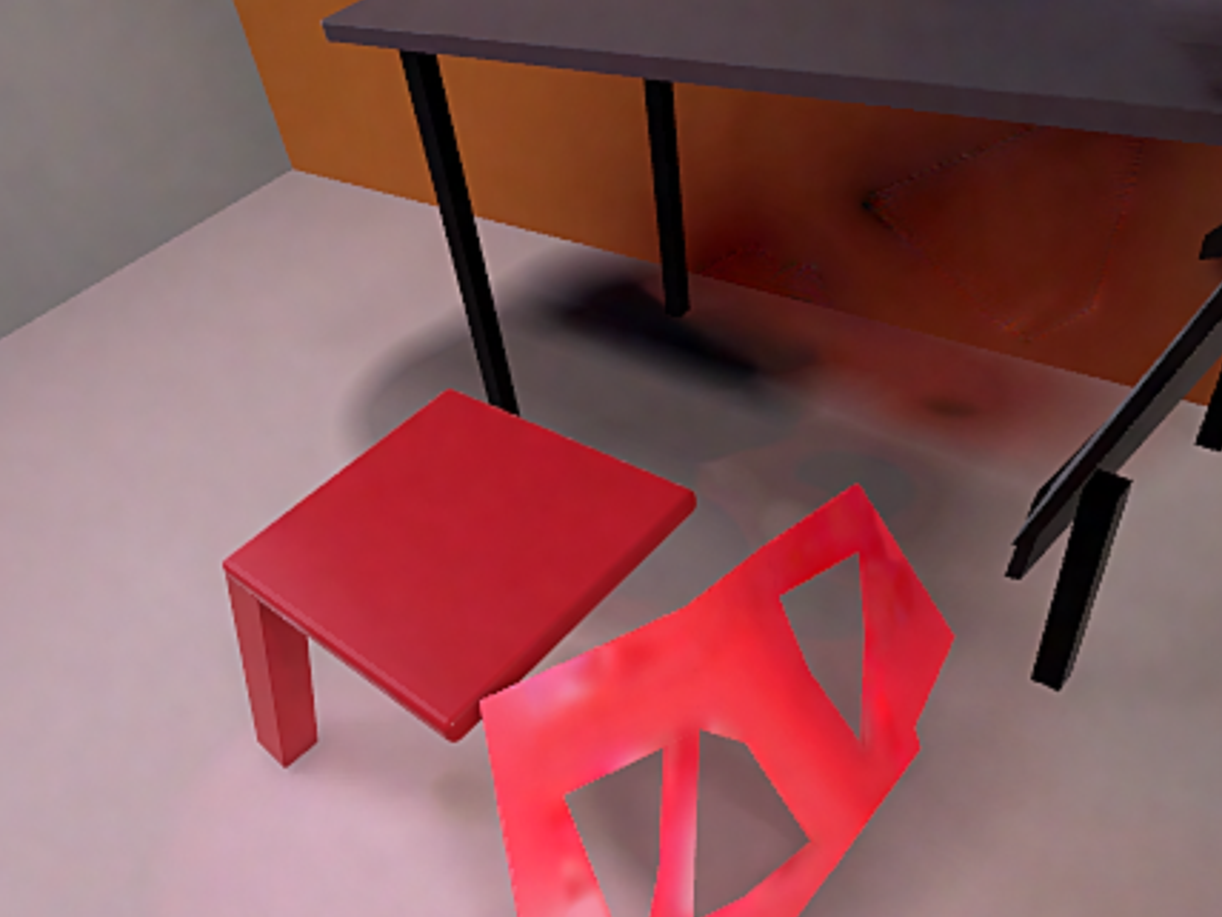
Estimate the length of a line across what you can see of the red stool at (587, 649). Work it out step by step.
Physical size ~ 51.9 cm
Edges: (407, 420), (797, 916)
Apparent size = sqrt((797 - 407)**2 + (916 - 420)**2) = 631 px
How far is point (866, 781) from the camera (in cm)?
83.5
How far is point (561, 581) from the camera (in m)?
0.705
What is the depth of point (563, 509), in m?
0.757
